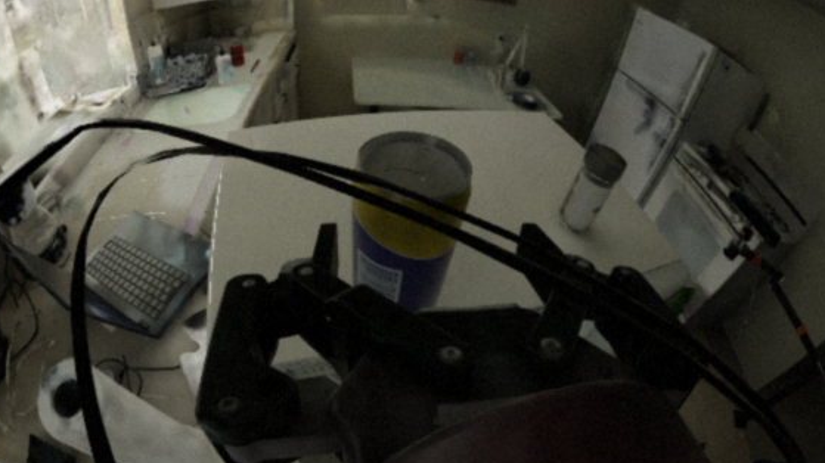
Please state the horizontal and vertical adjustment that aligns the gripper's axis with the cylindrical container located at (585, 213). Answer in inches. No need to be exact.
8 in to the right, 2 in down
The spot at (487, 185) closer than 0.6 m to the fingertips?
yep
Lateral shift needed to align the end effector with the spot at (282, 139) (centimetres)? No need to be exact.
13 cm to the left
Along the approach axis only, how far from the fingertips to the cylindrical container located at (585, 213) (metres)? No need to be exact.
0.14 m
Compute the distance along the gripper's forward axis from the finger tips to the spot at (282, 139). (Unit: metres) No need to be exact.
0.30 m
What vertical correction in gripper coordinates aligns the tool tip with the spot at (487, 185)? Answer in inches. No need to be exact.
2 in down
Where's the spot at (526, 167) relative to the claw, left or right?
right
